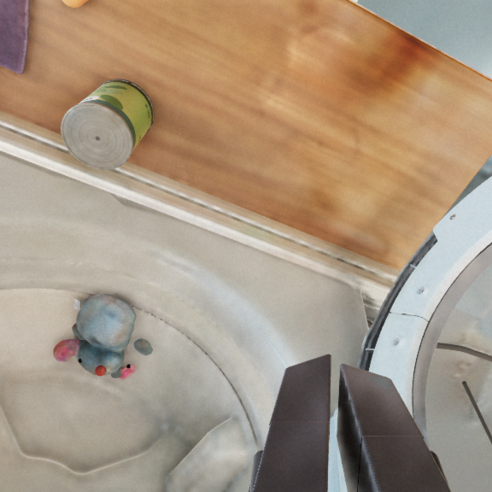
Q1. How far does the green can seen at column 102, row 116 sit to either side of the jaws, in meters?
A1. 0.125 meters to the left.

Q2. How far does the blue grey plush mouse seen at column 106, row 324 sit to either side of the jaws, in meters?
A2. 0.128 meters to the left.

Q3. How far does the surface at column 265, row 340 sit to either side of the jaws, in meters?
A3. 0.027 meters to the left.

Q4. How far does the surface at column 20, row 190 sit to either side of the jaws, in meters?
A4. 0.181 meters to the left.

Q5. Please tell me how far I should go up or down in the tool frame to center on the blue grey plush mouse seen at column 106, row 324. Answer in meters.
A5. 0.069 meters down.

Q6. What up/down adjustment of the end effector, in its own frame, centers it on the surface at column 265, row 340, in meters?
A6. 0.079 meters down.

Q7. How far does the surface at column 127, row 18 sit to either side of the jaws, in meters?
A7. 0.117 meters to the left.

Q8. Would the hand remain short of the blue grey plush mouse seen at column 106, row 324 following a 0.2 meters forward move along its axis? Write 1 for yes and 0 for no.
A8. 0

